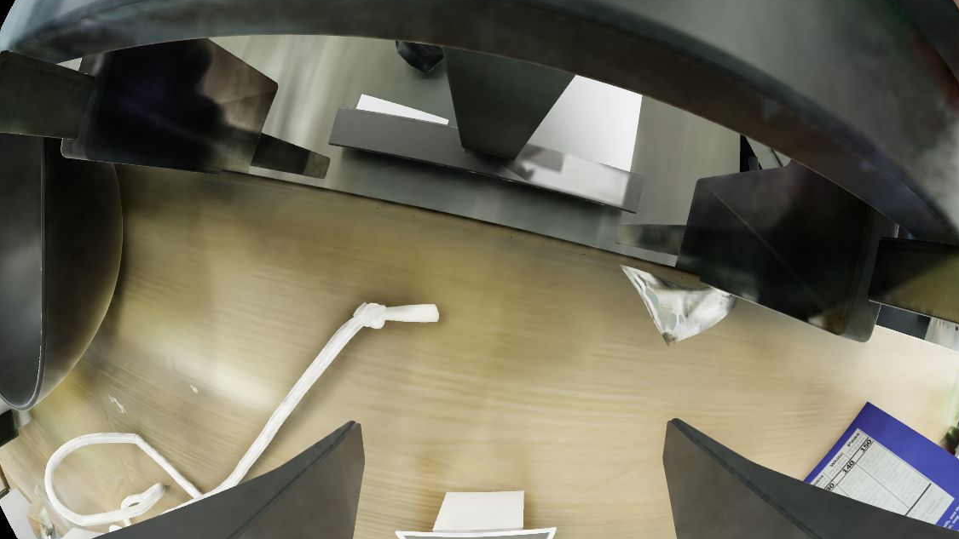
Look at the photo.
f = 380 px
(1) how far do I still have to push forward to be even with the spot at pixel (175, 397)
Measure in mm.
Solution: ~61 millimetres.
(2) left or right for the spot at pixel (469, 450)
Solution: Left.
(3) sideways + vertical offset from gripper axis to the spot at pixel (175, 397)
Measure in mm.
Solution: Left 179 millimetres; down 27 millimetres.
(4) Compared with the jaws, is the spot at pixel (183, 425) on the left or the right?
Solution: Left.
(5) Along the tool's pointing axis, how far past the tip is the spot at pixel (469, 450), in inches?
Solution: ~2.9 inches.
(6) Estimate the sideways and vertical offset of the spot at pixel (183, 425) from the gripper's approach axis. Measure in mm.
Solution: Left 178 millimetres; down 44 millimetres.
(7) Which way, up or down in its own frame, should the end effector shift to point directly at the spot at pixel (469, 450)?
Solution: Down.
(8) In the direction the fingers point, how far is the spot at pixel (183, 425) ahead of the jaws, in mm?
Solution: ~63 millimetres.
